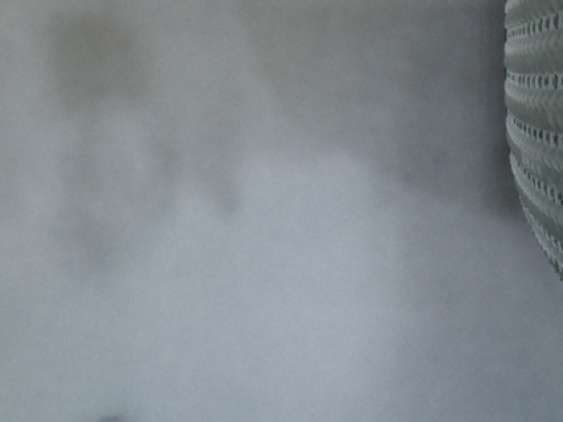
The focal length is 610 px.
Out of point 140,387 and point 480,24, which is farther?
point 140,387

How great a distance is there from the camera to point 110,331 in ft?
0.687

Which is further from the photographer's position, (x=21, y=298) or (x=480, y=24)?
(x=21, y=298)

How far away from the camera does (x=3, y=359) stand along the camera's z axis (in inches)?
8.41

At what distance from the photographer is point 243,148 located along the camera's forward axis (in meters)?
0.195

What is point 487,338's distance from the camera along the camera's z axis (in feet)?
0.665

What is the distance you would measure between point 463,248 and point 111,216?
116 millimetres

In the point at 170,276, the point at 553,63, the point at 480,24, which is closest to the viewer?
the point at 553,63

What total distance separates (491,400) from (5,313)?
0.169 m

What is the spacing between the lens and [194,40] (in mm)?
189

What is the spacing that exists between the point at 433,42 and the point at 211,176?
8.1cm

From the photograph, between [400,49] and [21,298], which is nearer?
[400,49]

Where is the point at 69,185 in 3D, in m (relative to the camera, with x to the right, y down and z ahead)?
(-0.070, -0.008, 0.200)

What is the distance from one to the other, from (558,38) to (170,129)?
12.1 centimetres

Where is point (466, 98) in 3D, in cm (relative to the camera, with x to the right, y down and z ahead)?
(5.7, -3.5, 18.8)

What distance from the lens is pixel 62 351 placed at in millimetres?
212

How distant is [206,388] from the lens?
21.2 cm

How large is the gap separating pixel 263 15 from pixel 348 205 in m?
0.065

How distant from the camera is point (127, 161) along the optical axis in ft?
0.648

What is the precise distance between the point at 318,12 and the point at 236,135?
0.045m

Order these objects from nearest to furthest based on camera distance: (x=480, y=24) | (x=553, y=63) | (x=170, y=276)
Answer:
(x=553, y=63)
(x=480, y=24)
(x=170, y=276)

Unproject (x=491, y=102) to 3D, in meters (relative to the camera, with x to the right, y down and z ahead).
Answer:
(0.065, -0.034, 0.188)

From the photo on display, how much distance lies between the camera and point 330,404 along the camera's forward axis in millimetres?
210
